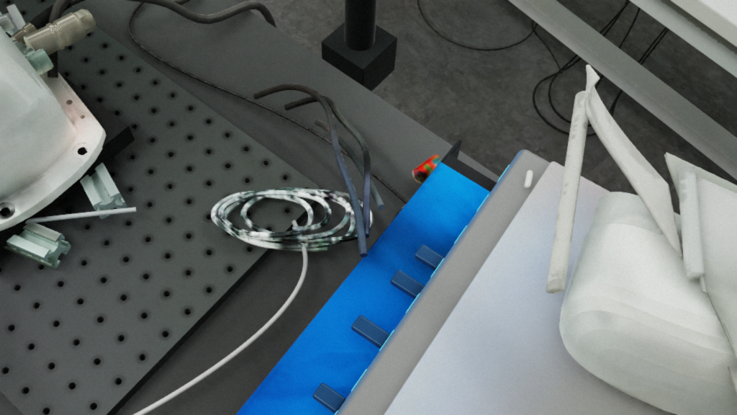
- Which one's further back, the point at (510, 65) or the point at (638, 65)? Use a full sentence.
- Of the pair the point at (510, 65) and the point at (638, 65), the one farther out is the point at (510, 65).
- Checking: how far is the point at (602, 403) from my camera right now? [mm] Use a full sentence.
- From the lens, the point at (602, 403) is about 438 mm away.
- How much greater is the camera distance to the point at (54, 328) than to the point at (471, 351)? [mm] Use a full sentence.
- The difference in camera distance, the point at (54, 328) minus the point at (471, 351), is 117 mm.
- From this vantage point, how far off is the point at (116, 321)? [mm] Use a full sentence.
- The distance from the camera to the point at (116, 321) comes out to 573 mm.
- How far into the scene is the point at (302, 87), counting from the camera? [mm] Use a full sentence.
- The point at (302, 87) lies at roughly 613 mm from the camera.
